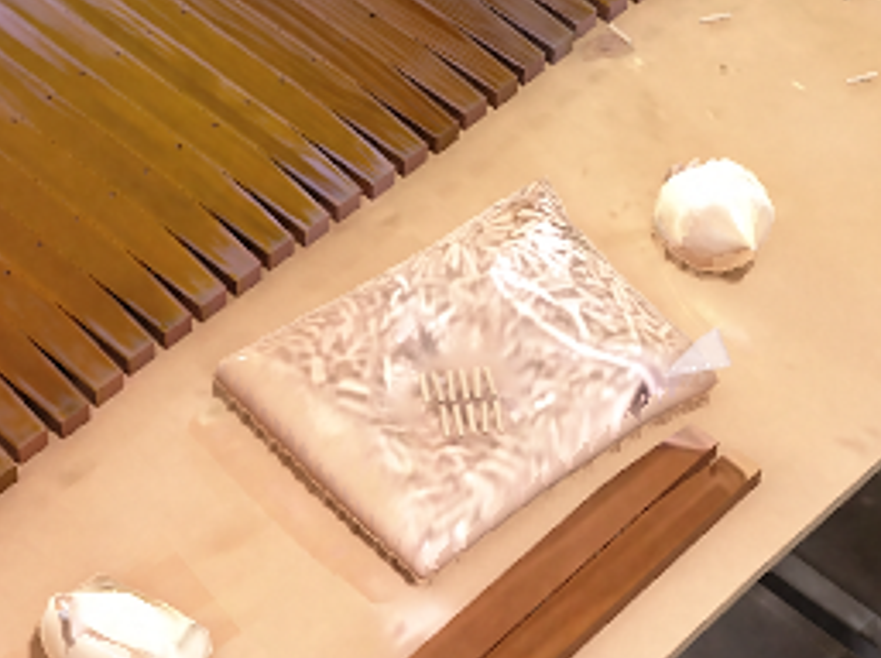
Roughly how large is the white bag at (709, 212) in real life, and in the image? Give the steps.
Physical size: about 10.3 cm
Opposite edges: (658, 196), (767, 232)
Size in the image = sqrt((767 - 658)^2 + (232 - 196)^2) = 115 px
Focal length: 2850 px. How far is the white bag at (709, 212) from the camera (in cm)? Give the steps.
Depth = focal length * physical size / size in the image = 2850 * 10.3 / 115 = 255.3 cm
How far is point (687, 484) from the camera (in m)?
2.265
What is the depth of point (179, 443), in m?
2.314
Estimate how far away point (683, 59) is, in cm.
261.9
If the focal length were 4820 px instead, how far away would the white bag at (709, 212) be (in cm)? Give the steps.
Depth = focal length * physical size / size in the image = 4820 * 10.3 / 115 = 431.7 cm
